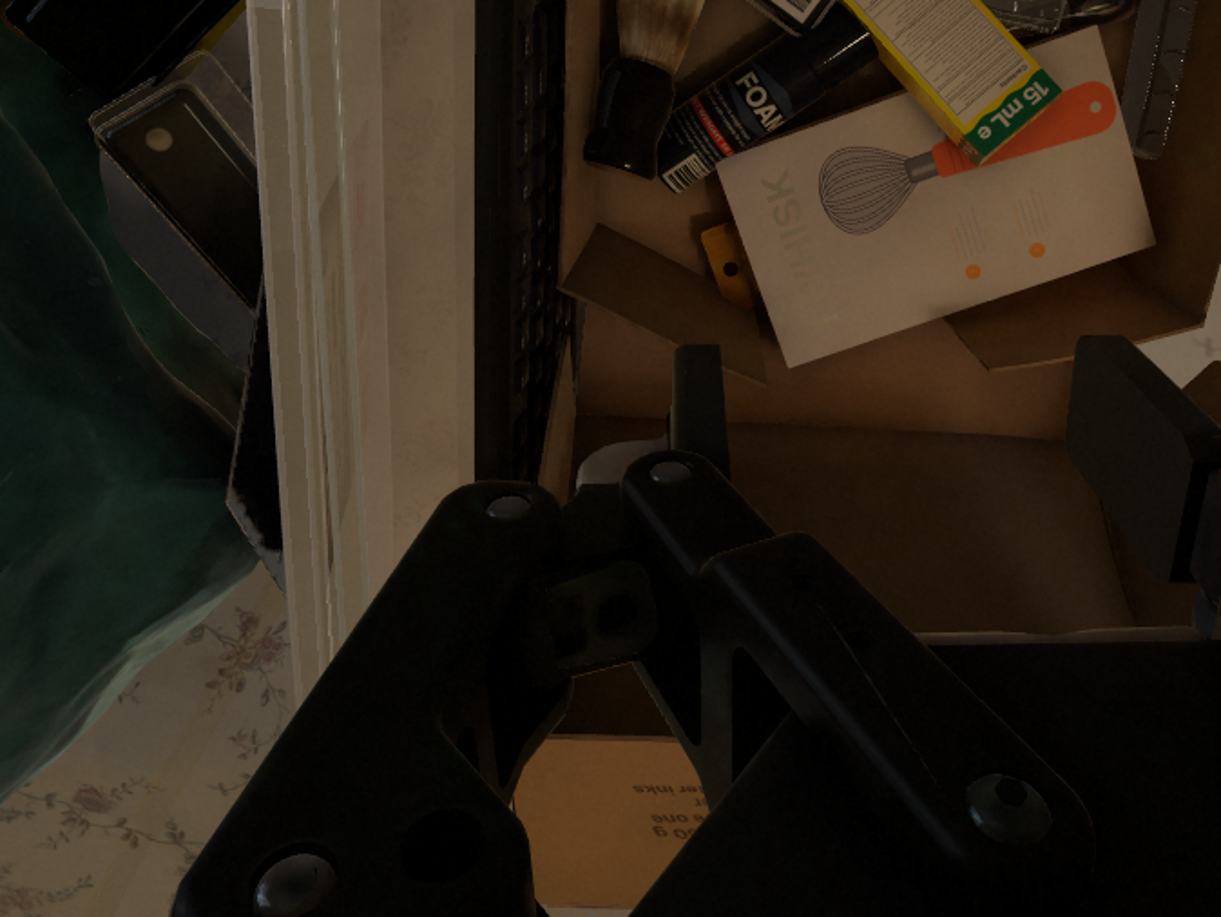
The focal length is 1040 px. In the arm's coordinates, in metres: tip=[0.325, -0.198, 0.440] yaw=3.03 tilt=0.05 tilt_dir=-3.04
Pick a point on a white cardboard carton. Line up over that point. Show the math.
White cardboard carton: pixel (814, 238)
Spot straight below the gripper: (706, 67)
Gap right in the image ≈ 0.049 m
Gap up in the image ≈ -0.078 m
Image right, in the arm's axes = (cos(yaw), sin(yaw)) = (cos(3.03), sin(3.03)) = (-0.994, 0.111)
Image up, in the arm's axes = (-sin(yaw), cos(yaw)) = (-0.111, -0.994)
Move = gap right · image right + gap up · image up = 0.049 · (-0.994, 0.111) + (-0.078) · (-0.111, -0.994) = (-0.040, 0.083) m
Target = tip + move = (0.325, -0.198) + (-0.040, 0.083) = (0.285, -0.115) m
Distance to move = √((-0.040)² + 0.083²) = 0.092 m
Already lined up (within 0.02 m)? 0.092 ≥ 0.02, so no
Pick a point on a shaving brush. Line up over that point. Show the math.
Shaving brush: pixel (651, 6)
Spot straight below the gripper: (706, 67)
Gap right in the image ≈ -0.028 m
Gap up in the image ≈ 0.031 m
Image right, in the arm's axes = (cos(yaw), sin(yaw)) = (cos(3.03), sin(3.03)) = (-0.994, 0.111)
Image up, in the arm's axes = (-sin(yaw), cos(yaw)) = (-0.111, -0.994)
Move = gap right · image right + gap up · image up = -0.028 · (-0.994, 0.111) + 0.031 · (-0.111, -0.994) = (0.024, -0.034) m
Target = tip + move = (0.325, -0.198) + (0.024, -0.034) = (0.349, -0.232) m
Distance to move = √(0.024² + (-0.034)²) = 0.042 m
Already lined up (within 0.02 m)? 0.042 ≥ 0.02, so no
